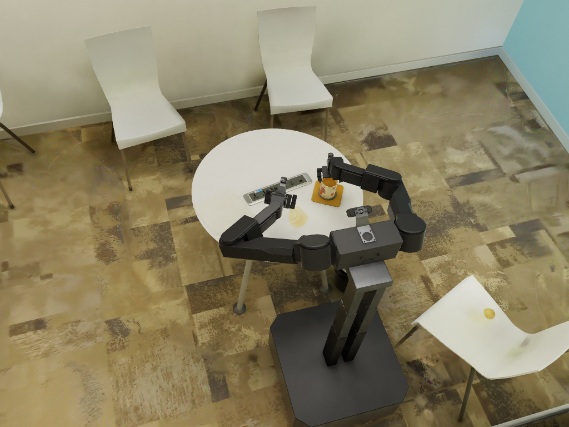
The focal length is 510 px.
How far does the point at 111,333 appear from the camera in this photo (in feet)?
9.559

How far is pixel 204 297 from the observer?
3.088 m

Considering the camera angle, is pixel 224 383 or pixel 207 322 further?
pixel 207 322

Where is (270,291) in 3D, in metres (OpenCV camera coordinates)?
(-0.087, 0.478, 3.144)

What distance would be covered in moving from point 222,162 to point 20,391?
5.265 ft

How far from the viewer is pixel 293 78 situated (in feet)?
12.181

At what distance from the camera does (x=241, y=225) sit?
6.969 feet

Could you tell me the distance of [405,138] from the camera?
158.74 inches

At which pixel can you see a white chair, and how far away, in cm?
[496, 341], 259.1 cm

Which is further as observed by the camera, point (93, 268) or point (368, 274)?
point (93, 268)

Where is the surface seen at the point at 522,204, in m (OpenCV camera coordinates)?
(1.713, -0.062, 3.704)

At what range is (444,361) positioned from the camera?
2.956m

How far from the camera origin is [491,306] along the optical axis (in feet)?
8.815

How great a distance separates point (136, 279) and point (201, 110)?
154.8cm

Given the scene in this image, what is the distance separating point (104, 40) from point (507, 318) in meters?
2.847

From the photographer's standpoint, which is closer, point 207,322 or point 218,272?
point 207,322

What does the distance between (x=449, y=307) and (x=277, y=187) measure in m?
1.092

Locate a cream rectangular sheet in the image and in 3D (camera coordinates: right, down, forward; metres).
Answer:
[209, 207], at (-0.377, -0.032, 2.589)

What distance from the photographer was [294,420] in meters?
2.511
